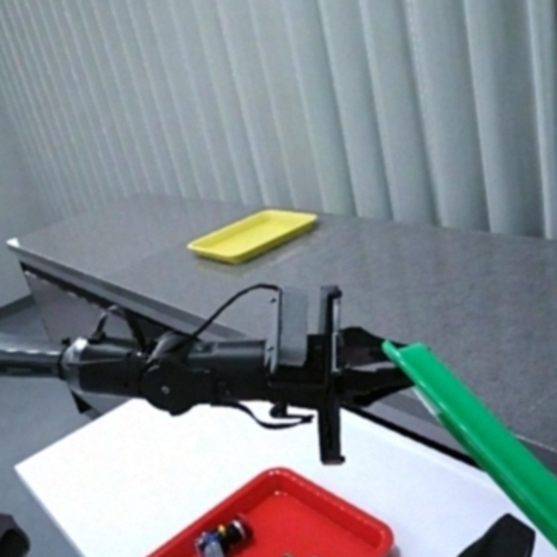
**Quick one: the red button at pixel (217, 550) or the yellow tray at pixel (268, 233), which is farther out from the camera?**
yellow tray

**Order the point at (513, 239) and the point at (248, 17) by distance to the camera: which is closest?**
point at (513, 239)

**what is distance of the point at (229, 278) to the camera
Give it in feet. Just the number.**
5

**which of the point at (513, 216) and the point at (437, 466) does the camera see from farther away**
point at (513, 216)

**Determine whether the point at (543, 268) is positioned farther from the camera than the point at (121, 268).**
no

